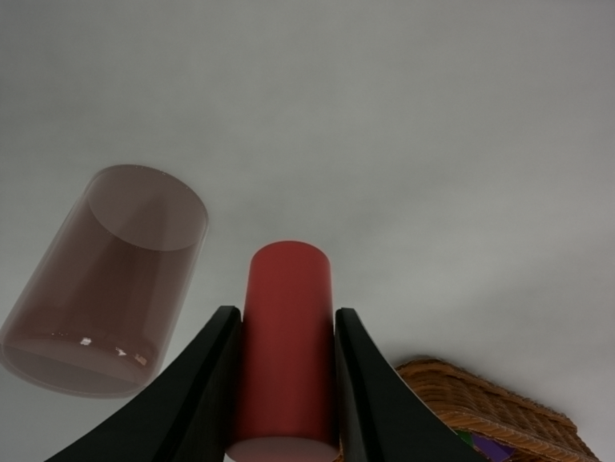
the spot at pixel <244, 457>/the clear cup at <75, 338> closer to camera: spot at pixel <244, 457>
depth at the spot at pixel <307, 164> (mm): 190
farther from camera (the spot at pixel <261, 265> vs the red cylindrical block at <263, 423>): spot at pixel <261, 265>
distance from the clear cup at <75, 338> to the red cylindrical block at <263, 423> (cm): 9
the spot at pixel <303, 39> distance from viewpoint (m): 0.15
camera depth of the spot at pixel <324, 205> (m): 0.21
